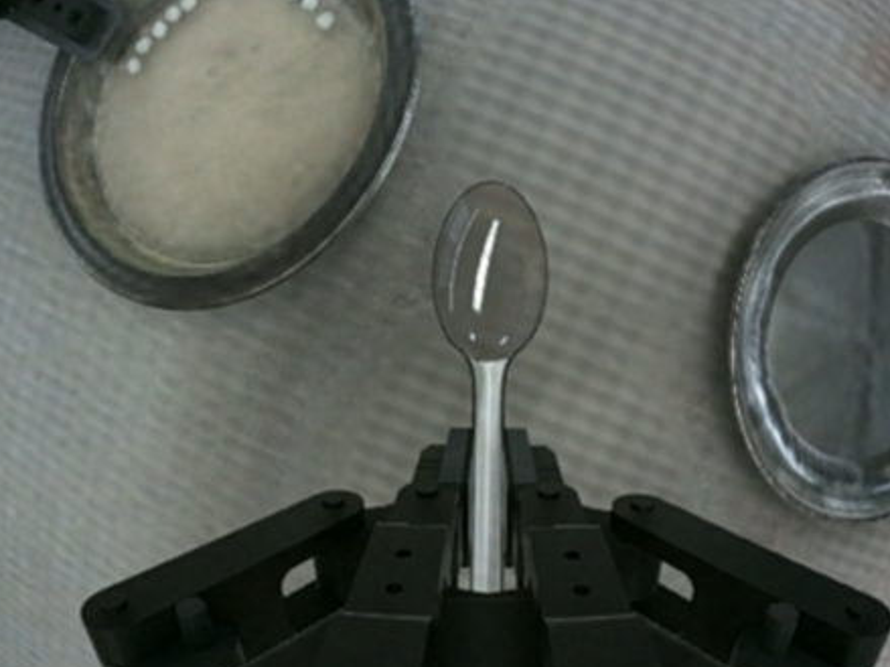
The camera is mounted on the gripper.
In the gripper's forward direction, the gap from the tips to the silver bowl near (248,169) measures 1.3 in.
The horizontal and vertical correction to target the silver dish near (832,376) is 5.2 in right and 0.5 in up.
Aligning the TCP with the silver bowl near (248,169) requires a shift to the left.
To face the silver bowl near (248,169) head-on, the arm should shift in its camera frame up.
Only counting the approach direction, the silver dish near (832,376) is forward of the fingertip plane by 1.8 in.
